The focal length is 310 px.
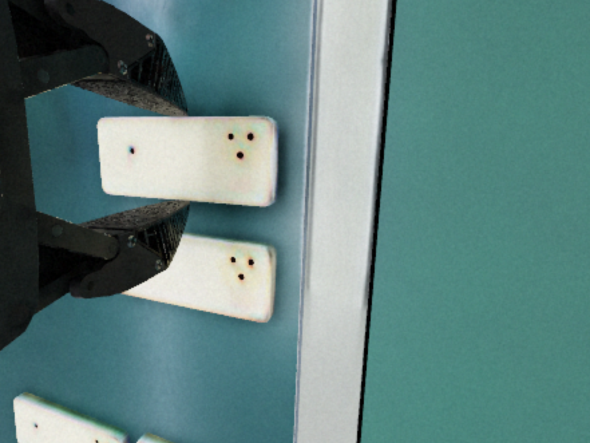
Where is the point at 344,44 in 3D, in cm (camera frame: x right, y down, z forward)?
(2.7, -9.3, 16.0)

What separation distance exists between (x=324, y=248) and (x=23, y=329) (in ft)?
0.45

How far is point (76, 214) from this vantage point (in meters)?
0.24

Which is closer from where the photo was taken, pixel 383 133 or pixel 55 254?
pixel 55 254

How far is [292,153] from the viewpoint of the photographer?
17.9 centimetres

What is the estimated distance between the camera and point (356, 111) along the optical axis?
0.538ft

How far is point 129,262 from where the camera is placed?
0.13m

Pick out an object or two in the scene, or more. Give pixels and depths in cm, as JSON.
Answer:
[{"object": "cream phone back cover", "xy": [246, 153], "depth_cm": 17.2}, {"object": "grey rail strip", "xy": [331, 232], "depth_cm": 17.9}]

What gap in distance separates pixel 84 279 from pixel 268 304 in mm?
107

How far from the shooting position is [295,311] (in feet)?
0.64

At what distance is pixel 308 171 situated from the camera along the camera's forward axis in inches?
7.02

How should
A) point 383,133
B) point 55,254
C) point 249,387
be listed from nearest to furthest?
point 55,254 → point 383,133 → point 249,387

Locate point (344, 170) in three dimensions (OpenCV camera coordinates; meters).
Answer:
(0.028, -0.029, 0.171)

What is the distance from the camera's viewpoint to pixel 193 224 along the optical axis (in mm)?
207

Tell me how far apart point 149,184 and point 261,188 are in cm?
7.6

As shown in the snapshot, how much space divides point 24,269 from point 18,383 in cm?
32.7

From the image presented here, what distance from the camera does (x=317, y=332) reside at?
19.3cm

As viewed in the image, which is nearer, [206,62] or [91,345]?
[206,62]
